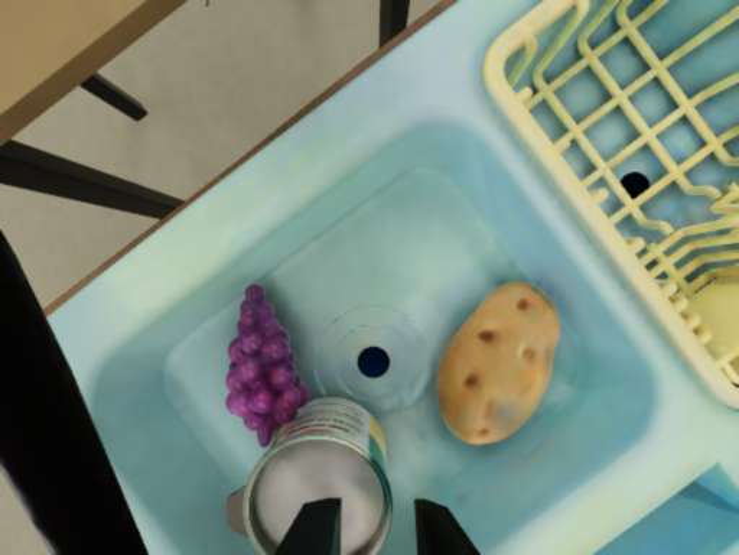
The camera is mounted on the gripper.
(1) please estimate depth for the potato at [526, 334]
Solution: 7.2 inches
(2) please estimate depth for the purple grapes at [259, 379]
Solution: 7.3 inches
(3) please estimate depth for pixel [283, 301]
Solution: 8.7 inches
(4) please estimate depth for the yellow dish rack at [710, 353]
Solution: 6.3 inches
(5) please estimate depth for pixel [41, 28]
Solution: 10.5 inches
